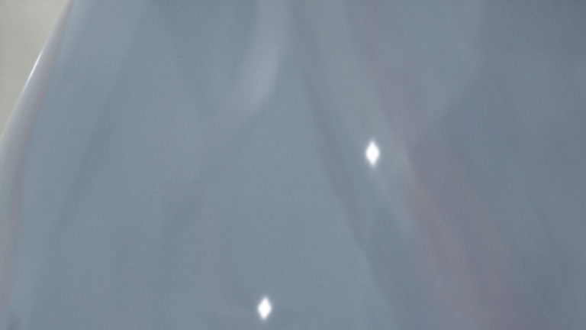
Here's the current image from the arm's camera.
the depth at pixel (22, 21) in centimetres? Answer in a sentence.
Pixel (22, 21) lies at roughly 17.1 cm from the camera.
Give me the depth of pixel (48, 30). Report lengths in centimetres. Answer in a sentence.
Pixel (48, 30) has a depth from the camera of 17.2 cm.
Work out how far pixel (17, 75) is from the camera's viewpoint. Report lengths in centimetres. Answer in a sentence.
Relative to the camera, pixel (17, 75) sits at a depth of 17.3 cm.
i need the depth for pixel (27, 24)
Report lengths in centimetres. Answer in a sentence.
The distance between the lens and pixel (27, 24) is 17.1 cm.
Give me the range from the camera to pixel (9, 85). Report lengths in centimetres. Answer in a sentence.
Measured from the camera, pixel (9, 85) is 17.3 cm away.
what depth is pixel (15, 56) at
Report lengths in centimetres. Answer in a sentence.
In camera coordinates, pixel (15, 56) has a depth of 17.2 cm.
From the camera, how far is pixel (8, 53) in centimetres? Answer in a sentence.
Pixel (8, 53) appears at a camera distance of 17.2 cm.
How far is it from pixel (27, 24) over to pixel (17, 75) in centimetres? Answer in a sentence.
Pixel (27, 24) and pixel (17, 75) are 1.6 cm apart.
